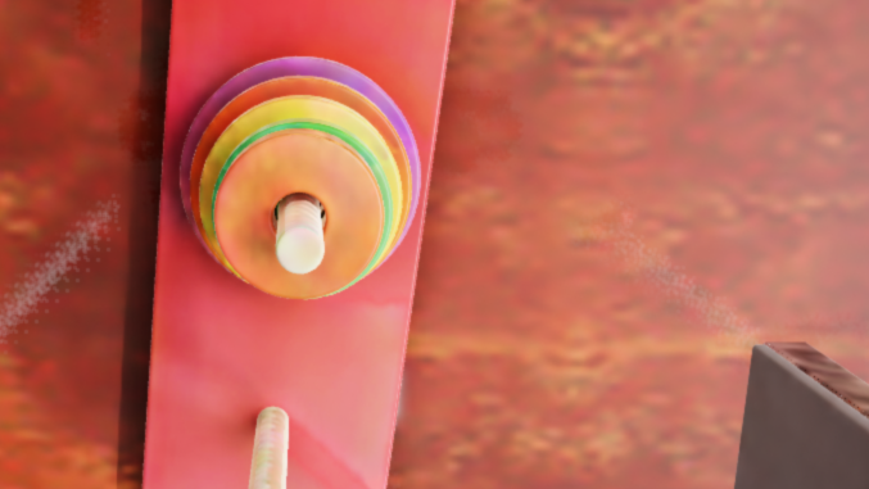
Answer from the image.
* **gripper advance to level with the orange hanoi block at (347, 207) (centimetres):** 3.6
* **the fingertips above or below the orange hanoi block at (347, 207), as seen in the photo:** below
